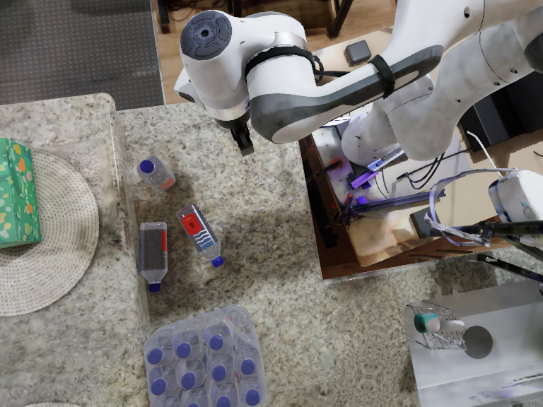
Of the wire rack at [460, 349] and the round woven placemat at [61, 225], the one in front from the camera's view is the round woven placemat.
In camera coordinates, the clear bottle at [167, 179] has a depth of 93 cm.
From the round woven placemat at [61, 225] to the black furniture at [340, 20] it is 163 cm.
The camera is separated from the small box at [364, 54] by 119 cm.
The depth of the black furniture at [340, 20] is 185 cm.
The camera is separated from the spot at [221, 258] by 96 cm.
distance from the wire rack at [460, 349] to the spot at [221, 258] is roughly 74 cm
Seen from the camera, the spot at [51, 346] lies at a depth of 83 cm.
